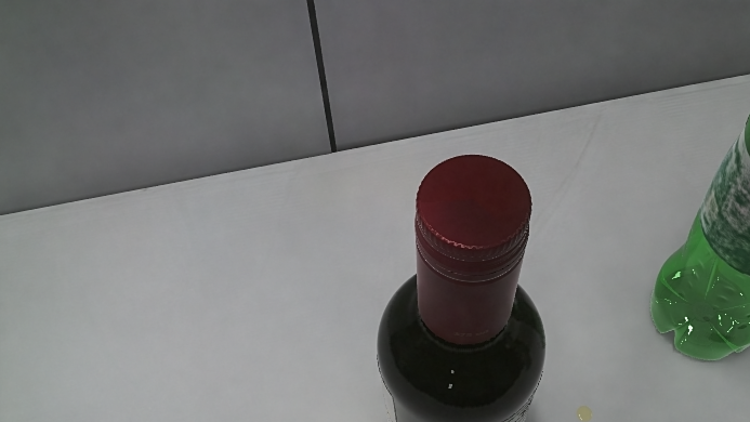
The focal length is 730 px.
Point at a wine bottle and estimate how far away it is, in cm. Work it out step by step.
Location: (442, 399)
Opposite edges: (376, 351), (545, 351)
Apparent size = 545 − 376 = 169 px
Real size ≈ 5.8 cm
Depth = focal length × real size ÷ apparent size = 730 × 5.8 ÷ 169 = 25.1 cm
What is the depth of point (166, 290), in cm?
44.0
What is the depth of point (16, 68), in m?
0.377
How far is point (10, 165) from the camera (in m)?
0.434
